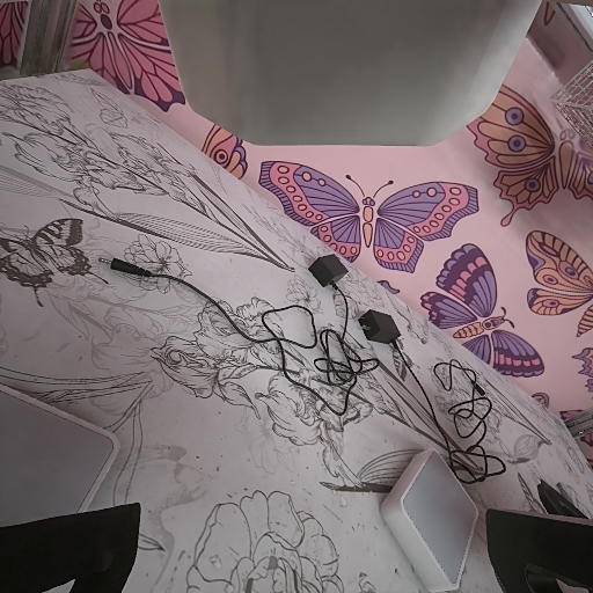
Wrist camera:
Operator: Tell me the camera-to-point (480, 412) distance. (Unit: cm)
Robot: about 50.7 cm
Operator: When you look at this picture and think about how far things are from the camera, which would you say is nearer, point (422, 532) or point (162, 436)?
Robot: point (162, 436)
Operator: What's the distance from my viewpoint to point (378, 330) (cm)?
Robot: about 41.9 cm
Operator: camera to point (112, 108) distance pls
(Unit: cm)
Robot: about 39.9 cm
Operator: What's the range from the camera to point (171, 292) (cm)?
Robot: about 27.5 cm
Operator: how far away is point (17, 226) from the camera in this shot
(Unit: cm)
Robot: about 22.7 cm
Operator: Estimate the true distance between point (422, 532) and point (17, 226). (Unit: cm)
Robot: about 36.7 cm
